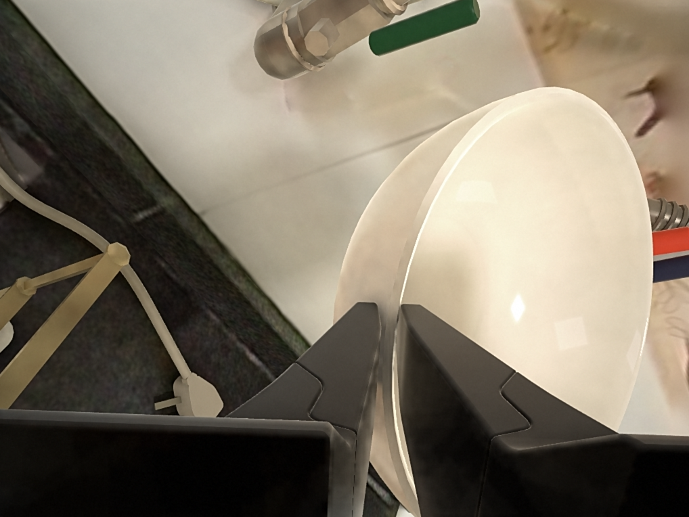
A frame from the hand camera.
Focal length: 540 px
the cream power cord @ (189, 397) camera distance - 46 centimeters
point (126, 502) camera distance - 4 centimeters
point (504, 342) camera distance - 19 centimeters
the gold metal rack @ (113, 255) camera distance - 27 centimeters
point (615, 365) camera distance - 18 centimeters
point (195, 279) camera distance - 51 centimeters
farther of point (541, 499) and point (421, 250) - Point (421, 250)
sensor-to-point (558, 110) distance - 14 centimeters
